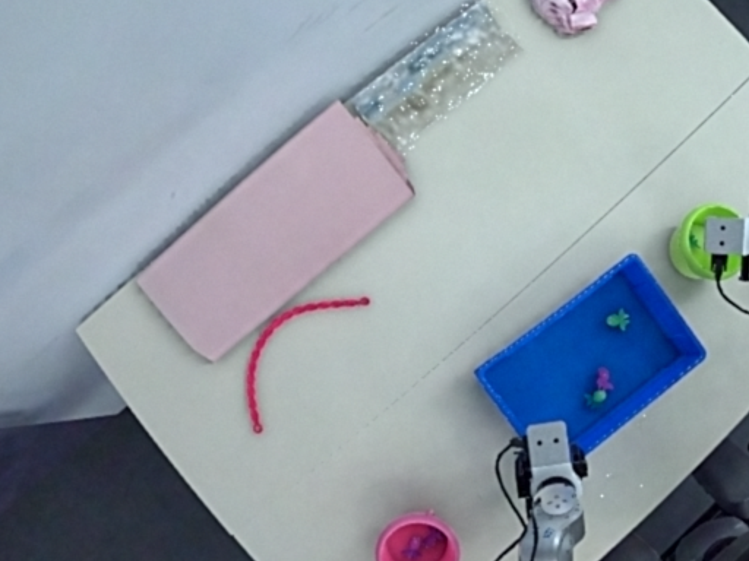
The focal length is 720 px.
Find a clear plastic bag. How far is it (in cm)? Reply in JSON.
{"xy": [473, 59], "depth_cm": 114.6}
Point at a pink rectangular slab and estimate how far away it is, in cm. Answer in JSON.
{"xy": [337, 171], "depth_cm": 105.9}
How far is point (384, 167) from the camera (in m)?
1.07
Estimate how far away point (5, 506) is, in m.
1.61
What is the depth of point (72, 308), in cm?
100.8
